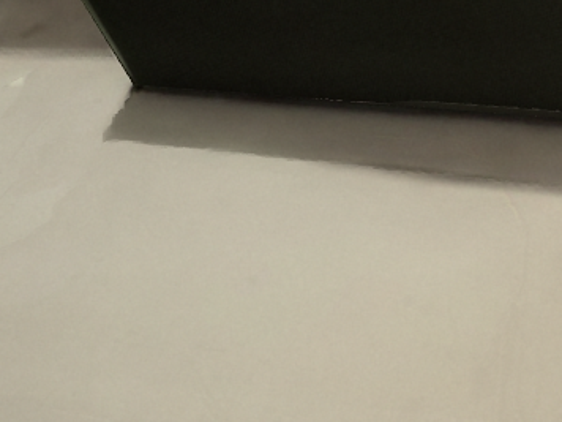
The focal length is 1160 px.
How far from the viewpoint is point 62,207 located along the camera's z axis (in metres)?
0.513

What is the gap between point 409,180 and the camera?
1.488 ft

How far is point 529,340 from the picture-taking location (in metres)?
0.381

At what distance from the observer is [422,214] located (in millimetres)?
438

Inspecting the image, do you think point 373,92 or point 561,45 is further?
point 373,92

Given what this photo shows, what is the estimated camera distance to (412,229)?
17.09 inches

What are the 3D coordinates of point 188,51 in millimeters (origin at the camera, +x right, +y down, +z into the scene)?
(-42, -72, 522)

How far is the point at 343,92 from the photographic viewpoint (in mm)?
497

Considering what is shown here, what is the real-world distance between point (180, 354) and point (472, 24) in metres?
0.164

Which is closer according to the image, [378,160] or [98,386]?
[98,386]

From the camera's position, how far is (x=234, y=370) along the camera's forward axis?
0.414 meters

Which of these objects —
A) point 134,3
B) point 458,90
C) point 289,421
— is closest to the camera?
point 289,421

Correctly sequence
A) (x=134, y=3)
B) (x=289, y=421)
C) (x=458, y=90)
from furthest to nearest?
(x=134, y=3) > (x=458, y=90) > (x=289, y=421)

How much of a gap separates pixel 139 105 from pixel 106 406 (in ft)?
0.578

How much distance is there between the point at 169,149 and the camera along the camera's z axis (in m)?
0.518

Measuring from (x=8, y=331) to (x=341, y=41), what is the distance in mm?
177

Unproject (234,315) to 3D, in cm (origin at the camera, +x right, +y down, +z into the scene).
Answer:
(-1.7, 3.9, 43.3)

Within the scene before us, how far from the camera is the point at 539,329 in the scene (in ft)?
1.255

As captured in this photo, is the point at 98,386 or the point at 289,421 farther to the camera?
the point at 98,386

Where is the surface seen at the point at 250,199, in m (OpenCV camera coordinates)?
(-0.013, -0.005, 0.476)

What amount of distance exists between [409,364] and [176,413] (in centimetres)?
8.4

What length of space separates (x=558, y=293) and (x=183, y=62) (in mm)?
219
